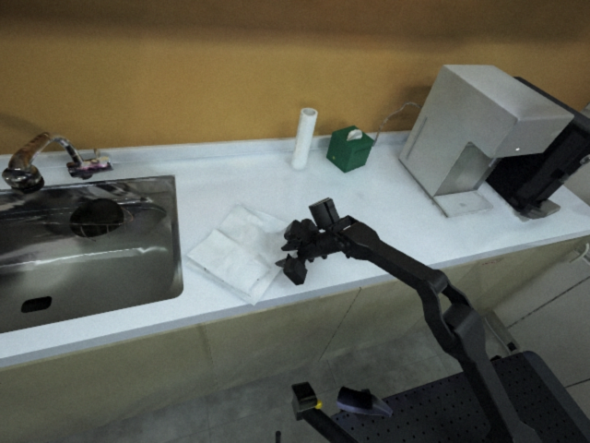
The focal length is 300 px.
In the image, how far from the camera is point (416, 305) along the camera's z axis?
1239mm

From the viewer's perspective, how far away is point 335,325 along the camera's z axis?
3.654 ft

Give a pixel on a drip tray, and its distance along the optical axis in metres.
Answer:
[466,202], 1.092 metres

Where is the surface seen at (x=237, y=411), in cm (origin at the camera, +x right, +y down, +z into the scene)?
(-25.2, 82.8, 132.4)

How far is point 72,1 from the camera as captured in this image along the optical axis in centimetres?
70.6

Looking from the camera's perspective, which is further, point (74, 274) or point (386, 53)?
point (386, 53)

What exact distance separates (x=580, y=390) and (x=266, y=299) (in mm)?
1652

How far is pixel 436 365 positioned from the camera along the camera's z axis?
5.172ft

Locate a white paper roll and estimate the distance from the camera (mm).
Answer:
[309,125], 995 mm

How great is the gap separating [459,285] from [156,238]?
1.16 metres

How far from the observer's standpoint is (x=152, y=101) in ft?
3.04

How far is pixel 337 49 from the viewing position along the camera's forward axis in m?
0.97

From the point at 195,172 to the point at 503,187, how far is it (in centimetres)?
114.6

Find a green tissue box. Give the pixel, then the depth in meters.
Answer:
(349, 147), 1.074 meters

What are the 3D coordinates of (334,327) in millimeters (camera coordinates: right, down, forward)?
(146, 393, 1126)

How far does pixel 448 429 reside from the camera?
2.203ft

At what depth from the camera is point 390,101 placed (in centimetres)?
119.1

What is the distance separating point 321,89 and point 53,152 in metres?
0.89

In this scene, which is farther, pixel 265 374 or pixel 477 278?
pixel 265 374

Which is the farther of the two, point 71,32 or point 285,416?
point 285,416

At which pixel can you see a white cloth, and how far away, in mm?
(253,260), 814 mm
